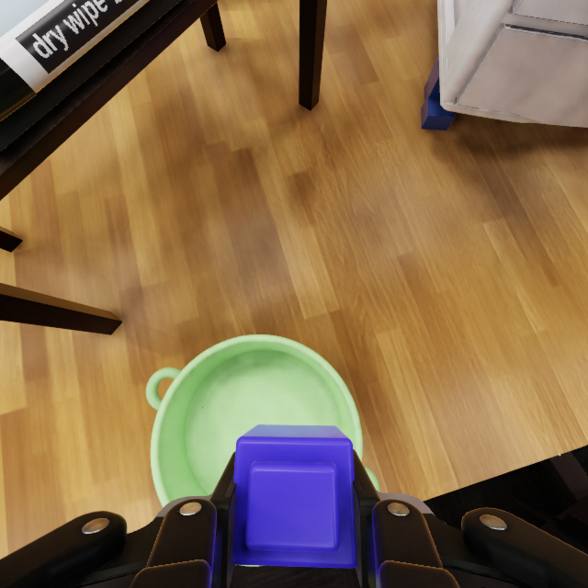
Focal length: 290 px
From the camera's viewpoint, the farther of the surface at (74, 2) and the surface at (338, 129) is the surface at (338, 129).
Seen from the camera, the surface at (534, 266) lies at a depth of 32.2 cm.
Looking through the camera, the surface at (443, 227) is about 33.3 cm away.
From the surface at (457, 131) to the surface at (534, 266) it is 18.7 cm.
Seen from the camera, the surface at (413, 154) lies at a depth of 35.5 cm.
